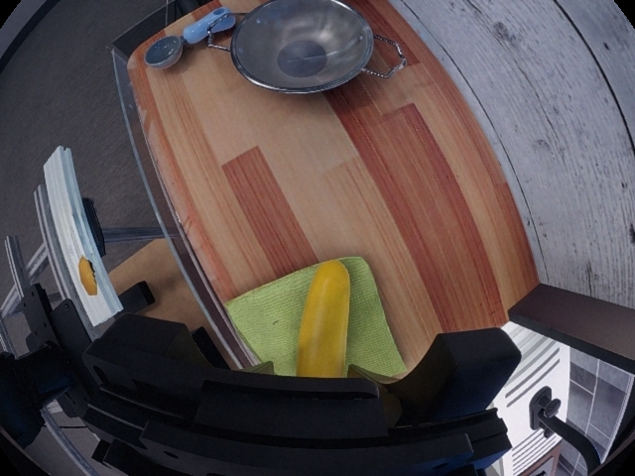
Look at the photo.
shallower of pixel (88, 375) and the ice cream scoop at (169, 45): The ice cream scoop at (169, 45)
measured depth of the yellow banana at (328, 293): 0.140 m
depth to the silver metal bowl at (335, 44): 0.163 m
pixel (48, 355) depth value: 0.157 m
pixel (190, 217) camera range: 0.172 m
